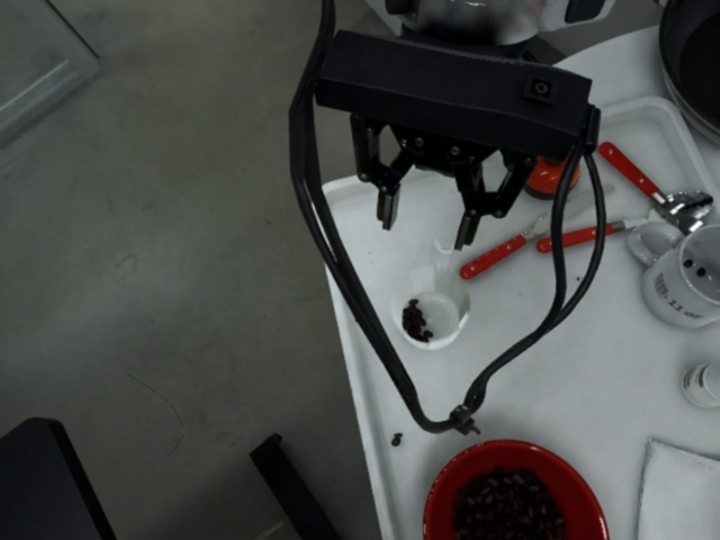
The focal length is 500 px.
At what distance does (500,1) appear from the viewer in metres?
0.259

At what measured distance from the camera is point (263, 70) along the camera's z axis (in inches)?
65.37

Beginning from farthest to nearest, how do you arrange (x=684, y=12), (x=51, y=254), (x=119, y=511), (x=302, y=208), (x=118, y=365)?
(x=51, y=254)
(x=118, y=365)
(x=119, y=511)
(x=684, y=12)
(x=302, y=208)

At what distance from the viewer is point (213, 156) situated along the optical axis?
158.1 cm

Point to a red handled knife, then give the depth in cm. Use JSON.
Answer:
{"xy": [468, 269], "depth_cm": 58.5}

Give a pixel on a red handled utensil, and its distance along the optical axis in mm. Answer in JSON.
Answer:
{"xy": [691, 223], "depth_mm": 563}

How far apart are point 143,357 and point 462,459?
45.62 inches

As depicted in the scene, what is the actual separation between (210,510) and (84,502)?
0.946 metres

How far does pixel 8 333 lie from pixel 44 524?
1336 millimetres

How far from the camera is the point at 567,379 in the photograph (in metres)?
0.542

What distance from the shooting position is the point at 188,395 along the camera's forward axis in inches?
53.19

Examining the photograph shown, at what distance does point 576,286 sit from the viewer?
57.2 cm

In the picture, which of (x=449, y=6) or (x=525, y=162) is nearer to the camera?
(x=449, y=6)

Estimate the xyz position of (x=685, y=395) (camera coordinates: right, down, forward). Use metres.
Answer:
(0.335, 0.129, 0.518)

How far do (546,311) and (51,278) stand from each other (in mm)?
1494

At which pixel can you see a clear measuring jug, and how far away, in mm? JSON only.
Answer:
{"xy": [446, 318], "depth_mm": 578}

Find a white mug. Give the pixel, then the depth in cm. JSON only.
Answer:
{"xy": [675, 284], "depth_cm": 48.2}

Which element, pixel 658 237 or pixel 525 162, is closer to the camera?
pixel 525 162

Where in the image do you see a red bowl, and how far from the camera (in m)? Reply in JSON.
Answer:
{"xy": [591, 516], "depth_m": 0.456}

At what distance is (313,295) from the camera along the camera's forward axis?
4.557 ft

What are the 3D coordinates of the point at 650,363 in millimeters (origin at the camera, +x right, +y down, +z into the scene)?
(309, 100, 535)

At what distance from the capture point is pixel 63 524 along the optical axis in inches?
15.96
